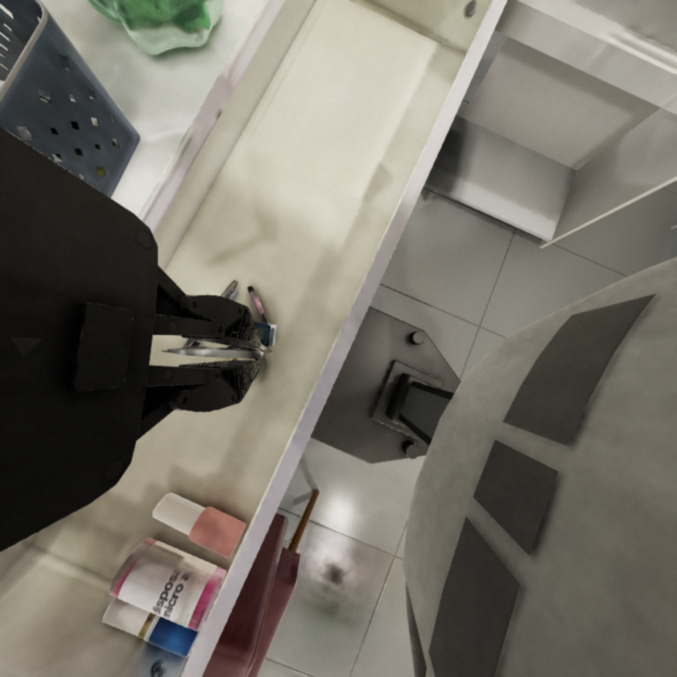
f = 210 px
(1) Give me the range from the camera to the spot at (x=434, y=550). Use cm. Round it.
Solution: 9
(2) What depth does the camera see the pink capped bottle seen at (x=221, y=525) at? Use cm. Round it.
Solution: 26
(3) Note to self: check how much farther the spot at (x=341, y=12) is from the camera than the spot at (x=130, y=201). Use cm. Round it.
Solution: 18
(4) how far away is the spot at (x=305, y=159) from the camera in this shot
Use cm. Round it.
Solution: 33
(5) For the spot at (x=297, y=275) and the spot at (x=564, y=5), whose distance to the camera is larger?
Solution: spot at (x=564, y=5)
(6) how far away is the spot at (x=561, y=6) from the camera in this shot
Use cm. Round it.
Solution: 57
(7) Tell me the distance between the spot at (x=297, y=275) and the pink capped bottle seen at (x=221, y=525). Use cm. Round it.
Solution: 34
